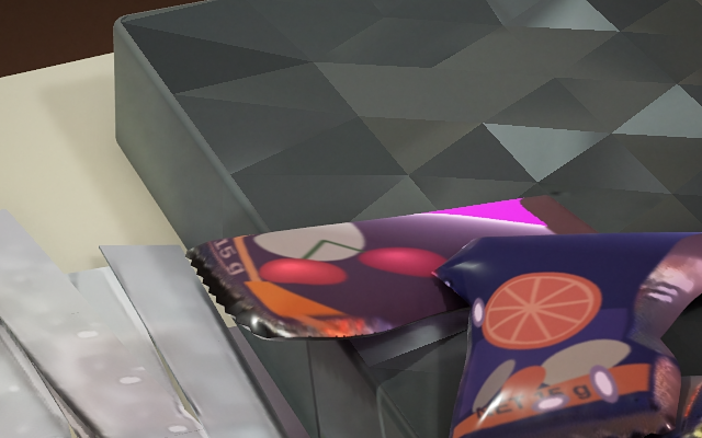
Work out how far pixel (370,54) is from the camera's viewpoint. 60.7 cm
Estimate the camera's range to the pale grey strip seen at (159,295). 57.7 cm
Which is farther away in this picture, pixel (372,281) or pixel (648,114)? pixel (648,114)
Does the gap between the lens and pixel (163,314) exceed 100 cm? no
